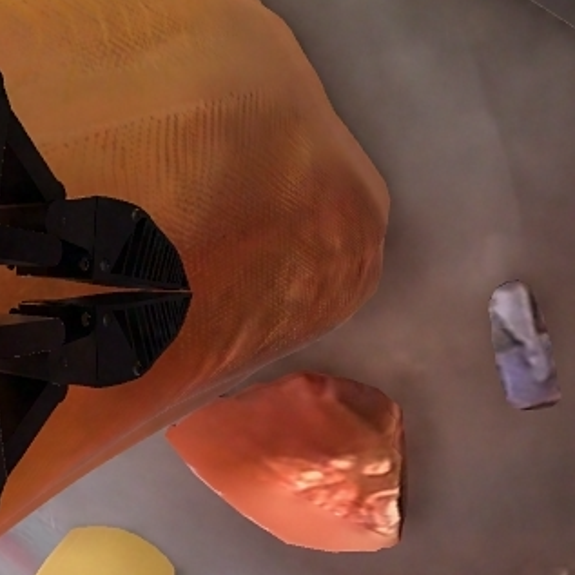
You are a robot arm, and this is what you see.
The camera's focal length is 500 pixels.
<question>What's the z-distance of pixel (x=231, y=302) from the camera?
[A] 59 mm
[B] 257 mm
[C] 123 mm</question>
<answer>[B] 257 mm</answer>
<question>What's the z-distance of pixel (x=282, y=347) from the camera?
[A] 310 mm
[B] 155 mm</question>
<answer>[A] 310 mm</answer>
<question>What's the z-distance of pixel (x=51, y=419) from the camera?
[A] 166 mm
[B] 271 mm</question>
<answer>[A] 166 mm</answer>
